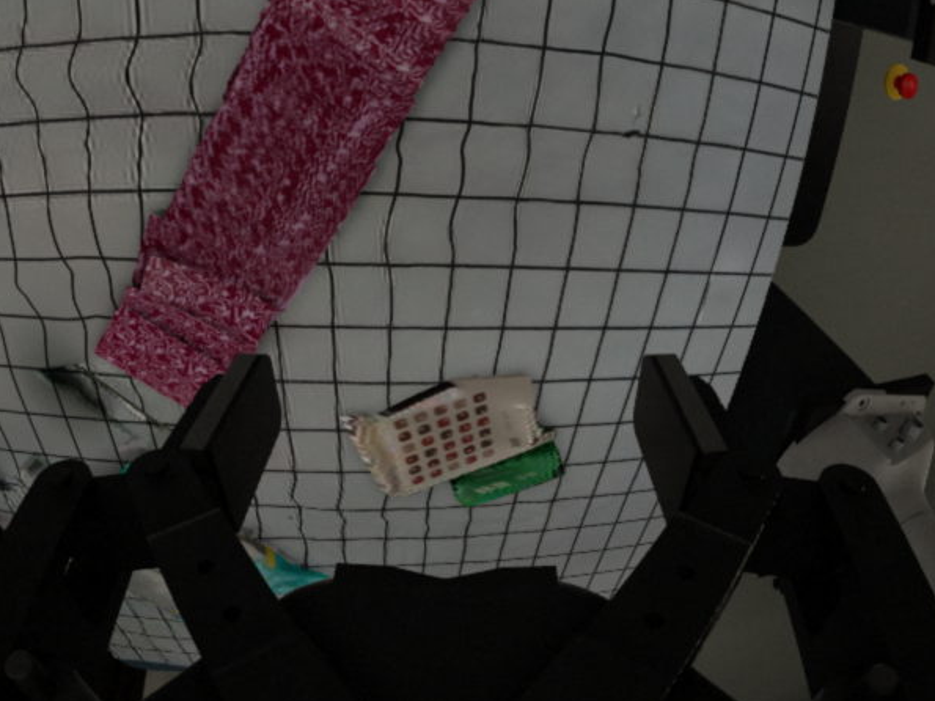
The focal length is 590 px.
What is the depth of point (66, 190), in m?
0.310
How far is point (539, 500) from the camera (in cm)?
51.4
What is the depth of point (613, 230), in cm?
38.6
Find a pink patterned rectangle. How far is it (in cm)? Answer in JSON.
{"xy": [159, 311], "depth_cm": 35.7}
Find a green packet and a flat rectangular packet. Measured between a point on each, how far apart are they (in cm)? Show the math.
Green packet: pixel (541, 470), depth: about 49.0 cm
Flat rectangular packet: pixel (396, 451), depth: about 45.0 cm
Gap across the image: about 12.2 cm
Depth gap = 49.0 - 45.0 = 4.0 cm
Straight-line distance = sqrt(gap across the image^2 + depth gap^2) = sqrt(12.2^2 + 4.0^2) = 12.8 cm
